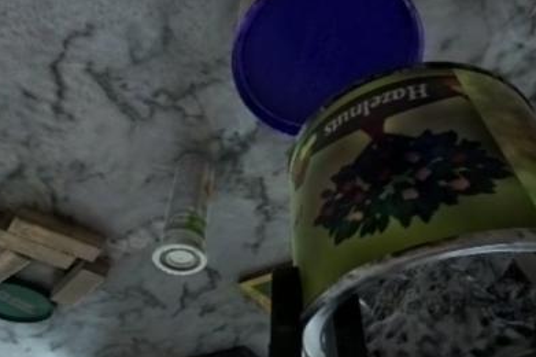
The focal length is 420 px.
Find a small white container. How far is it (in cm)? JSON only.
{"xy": [200, 173], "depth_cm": 30.5}
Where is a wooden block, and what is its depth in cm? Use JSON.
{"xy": [85, 279], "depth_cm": 40.7}
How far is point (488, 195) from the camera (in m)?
0.084
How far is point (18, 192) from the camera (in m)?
0.347
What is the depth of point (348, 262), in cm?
8.9
